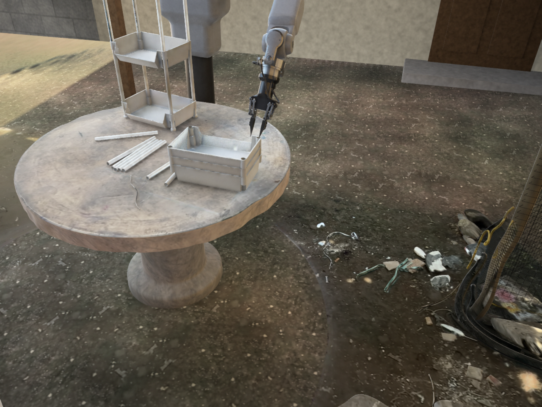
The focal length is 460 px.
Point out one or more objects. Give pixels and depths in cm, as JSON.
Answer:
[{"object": "white tray", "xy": [175, 52], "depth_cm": 174.0}]

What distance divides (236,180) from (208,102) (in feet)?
2.783

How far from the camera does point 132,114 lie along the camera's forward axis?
6.483 feet

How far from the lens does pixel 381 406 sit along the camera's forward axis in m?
1.529

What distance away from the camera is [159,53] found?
5.553 ft

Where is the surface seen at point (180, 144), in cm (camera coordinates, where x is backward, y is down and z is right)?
(-156.1, -20.3, -31.0)

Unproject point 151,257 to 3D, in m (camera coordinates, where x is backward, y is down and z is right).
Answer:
(-1.864, 0.219, -0.488)

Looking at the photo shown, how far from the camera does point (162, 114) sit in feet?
6.497

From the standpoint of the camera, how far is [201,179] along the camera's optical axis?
1519mm

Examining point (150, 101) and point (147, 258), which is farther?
point (150, 101)

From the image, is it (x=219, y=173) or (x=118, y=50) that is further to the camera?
(x=118, y=50)

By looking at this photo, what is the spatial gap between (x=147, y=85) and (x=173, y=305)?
96.7 centimetres

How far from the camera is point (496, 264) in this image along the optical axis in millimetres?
1724

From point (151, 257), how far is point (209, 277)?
0.883 ft

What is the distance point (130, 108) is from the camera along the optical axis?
6.481 ft

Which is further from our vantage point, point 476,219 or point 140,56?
point 476,219

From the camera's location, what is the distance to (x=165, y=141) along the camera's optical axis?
176.9 centimetres

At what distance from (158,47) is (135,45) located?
0.325 ft
